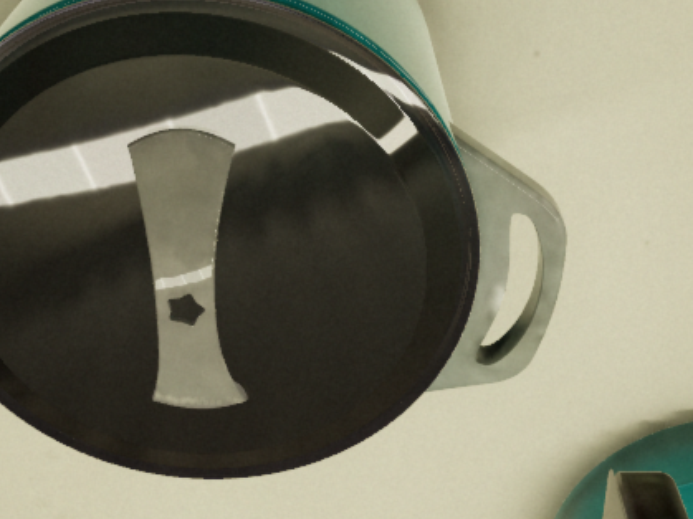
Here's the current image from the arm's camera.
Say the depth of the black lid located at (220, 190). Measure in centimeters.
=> 22.8 centimeters.
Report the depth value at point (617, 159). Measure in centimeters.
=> 33.3 centimeters.
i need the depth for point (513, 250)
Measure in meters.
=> 0.348 meters.
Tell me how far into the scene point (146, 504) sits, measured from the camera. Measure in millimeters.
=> 399 millimeters.
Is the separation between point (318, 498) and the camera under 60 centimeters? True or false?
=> True.
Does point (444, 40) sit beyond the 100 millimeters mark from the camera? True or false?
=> True.
